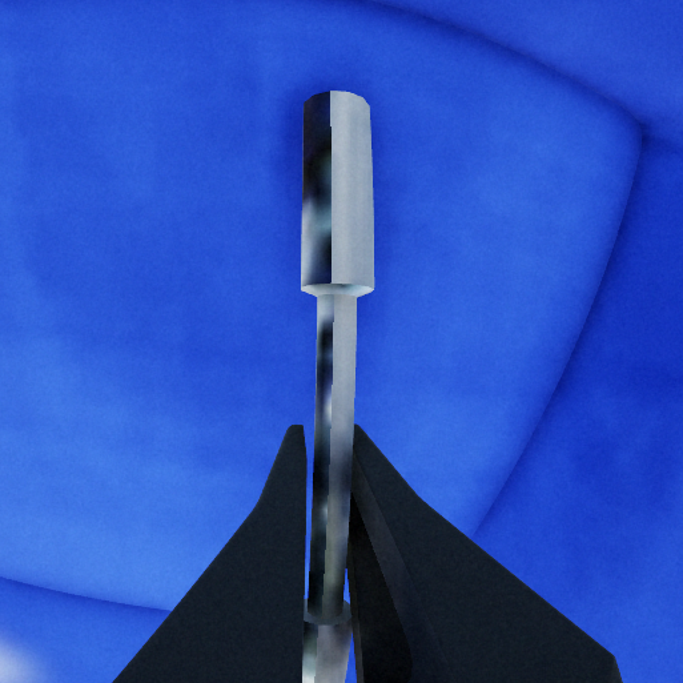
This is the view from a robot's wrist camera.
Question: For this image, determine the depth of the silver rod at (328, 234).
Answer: 8.5 centimetres.

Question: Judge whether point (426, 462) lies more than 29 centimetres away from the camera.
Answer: Nope.

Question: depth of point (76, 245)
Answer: 11.2 centimetres.

